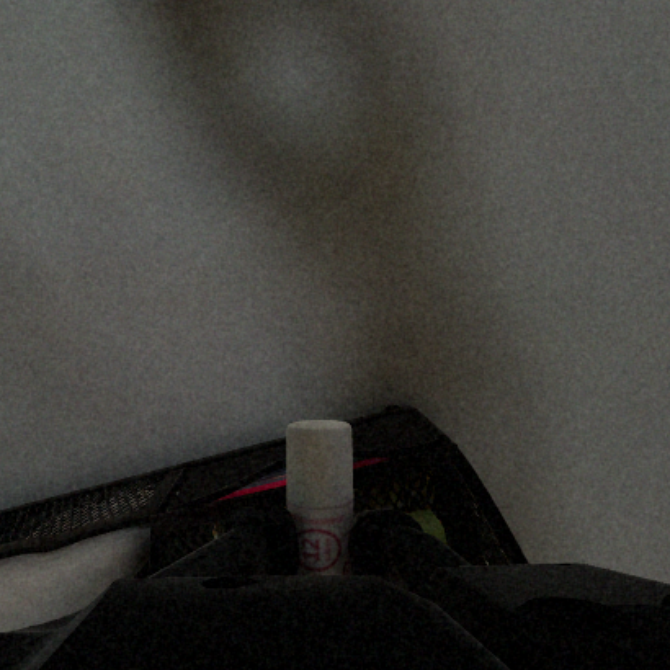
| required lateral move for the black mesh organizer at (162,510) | left |
